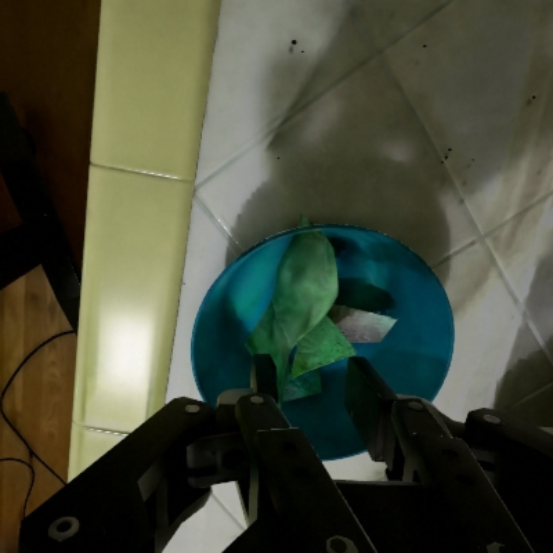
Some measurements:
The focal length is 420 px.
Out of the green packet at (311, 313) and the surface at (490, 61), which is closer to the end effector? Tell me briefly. closer: the green packet
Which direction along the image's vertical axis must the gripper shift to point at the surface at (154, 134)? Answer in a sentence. Go up.
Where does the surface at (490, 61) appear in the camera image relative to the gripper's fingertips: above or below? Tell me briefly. In the camera image, the surface at (490, 61) is above the gripper's fingertips.
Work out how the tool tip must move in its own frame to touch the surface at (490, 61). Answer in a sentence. It's 0.092 m right, 0.134 m up and 0.060 m forward in the gripper's frame.
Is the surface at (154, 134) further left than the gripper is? Yep
